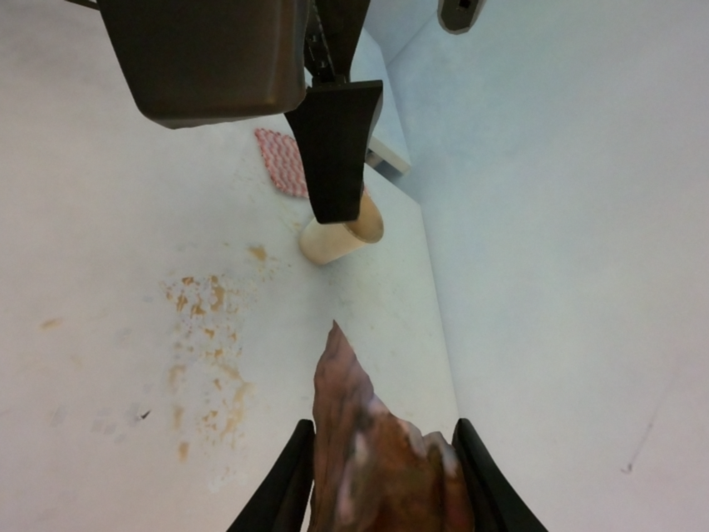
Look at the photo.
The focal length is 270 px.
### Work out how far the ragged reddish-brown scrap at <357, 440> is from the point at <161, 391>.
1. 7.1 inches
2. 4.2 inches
1

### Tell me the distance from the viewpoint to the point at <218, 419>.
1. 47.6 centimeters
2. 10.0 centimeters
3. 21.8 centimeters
3

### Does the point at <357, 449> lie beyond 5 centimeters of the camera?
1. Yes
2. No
1

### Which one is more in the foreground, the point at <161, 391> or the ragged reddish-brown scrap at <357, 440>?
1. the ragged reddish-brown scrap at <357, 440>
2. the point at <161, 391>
1

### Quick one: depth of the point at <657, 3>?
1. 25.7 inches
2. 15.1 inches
2

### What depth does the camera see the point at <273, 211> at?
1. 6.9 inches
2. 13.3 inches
2

